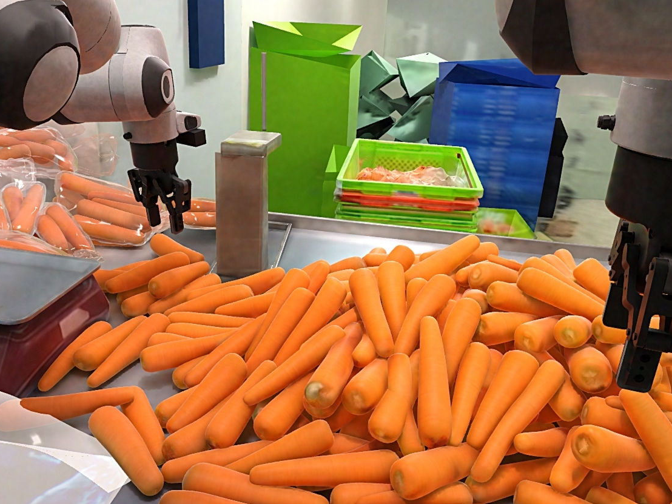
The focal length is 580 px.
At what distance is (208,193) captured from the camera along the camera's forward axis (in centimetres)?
250.3

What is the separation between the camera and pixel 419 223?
5.449 feet

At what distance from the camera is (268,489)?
67.5 centimetres

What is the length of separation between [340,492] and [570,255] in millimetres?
958

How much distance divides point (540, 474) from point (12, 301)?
81.2 centimetres

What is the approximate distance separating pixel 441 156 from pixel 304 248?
2.837 feet

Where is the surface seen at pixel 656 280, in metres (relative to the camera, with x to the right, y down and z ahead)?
(0.197, 0.017, 0.357)

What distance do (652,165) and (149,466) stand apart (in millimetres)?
634

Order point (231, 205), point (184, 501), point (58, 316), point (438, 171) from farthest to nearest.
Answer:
point (438, 171), point (231, 205), point (58, 316), point (184, 501)

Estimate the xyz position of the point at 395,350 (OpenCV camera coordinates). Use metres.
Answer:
(0.083, 0.138, 0.819)

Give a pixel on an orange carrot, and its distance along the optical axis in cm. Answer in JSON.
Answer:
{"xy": [341, 369], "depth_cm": 76.3}

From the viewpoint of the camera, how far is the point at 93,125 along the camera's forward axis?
1.62 metres

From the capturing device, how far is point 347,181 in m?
1.64

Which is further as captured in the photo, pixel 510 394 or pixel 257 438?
pixel 257 438

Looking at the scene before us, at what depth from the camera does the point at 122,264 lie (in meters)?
1.34

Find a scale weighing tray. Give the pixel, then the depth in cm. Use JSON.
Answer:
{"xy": [36, 282], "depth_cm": 98.7}

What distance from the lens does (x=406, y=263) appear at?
1052 millimetres

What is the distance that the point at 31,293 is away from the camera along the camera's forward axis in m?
0.95

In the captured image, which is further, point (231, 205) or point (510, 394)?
point (231, 205)
